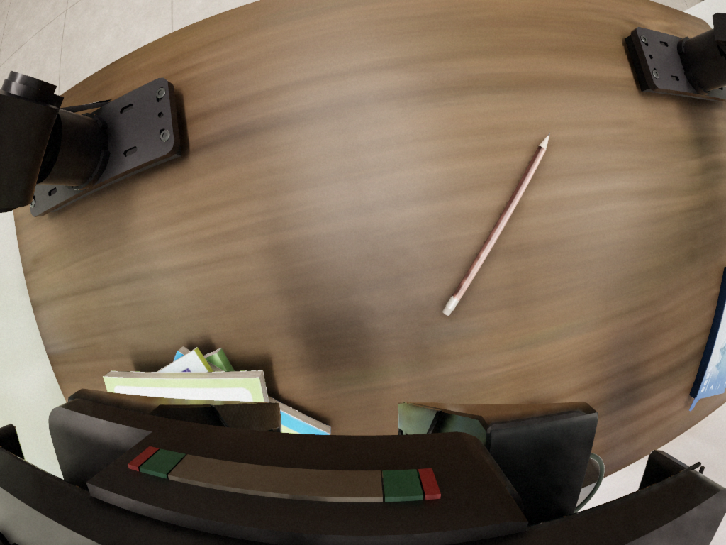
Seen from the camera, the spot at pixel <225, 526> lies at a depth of 2 cm.
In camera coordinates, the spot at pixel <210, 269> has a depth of 27 cm.
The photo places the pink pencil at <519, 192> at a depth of 26 cm.
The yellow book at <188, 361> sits 25 cm from the camera.
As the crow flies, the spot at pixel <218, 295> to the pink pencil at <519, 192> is 27 cm.
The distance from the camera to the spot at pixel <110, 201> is 26 cm.
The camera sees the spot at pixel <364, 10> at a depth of 24 cm.
